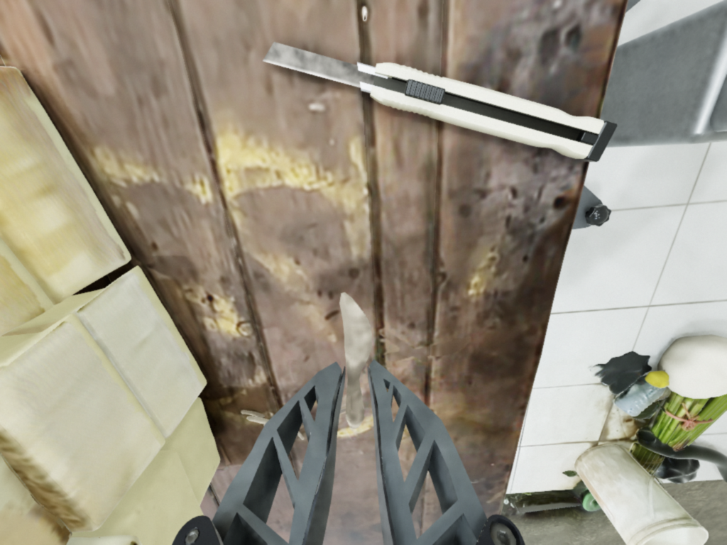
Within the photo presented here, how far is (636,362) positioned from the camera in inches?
45.82

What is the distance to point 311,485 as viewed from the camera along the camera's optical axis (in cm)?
6.9

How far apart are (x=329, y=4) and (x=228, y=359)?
0.784 ft

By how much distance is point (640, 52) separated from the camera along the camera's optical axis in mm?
308

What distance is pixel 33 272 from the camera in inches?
5.31

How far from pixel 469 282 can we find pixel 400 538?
6.21 inches

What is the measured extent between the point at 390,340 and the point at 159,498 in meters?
0.180

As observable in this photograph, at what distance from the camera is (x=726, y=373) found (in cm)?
100.8

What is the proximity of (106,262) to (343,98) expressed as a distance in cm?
17.1

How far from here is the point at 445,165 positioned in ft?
0.530

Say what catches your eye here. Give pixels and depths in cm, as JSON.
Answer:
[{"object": "off-white cylinder", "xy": [648, 515], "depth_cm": 113.2}, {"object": "cream utility knife", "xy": [497, 112], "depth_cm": 14.5}, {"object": "block", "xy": [61, 370], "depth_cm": 13.2}]

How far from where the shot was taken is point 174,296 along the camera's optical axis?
196 mm

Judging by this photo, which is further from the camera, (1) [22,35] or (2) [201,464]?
(2) [201,464]

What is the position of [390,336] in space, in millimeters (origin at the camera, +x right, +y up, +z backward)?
(21, -50, -211)

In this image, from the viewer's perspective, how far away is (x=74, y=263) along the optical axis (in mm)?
146

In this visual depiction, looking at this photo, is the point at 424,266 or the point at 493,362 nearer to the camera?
the point at 424,266

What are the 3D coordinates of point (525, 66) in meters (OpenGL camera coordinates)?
(0.086, 0.109, -0.142)

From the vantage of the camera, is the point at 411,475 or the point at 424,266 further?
the point at 424,266
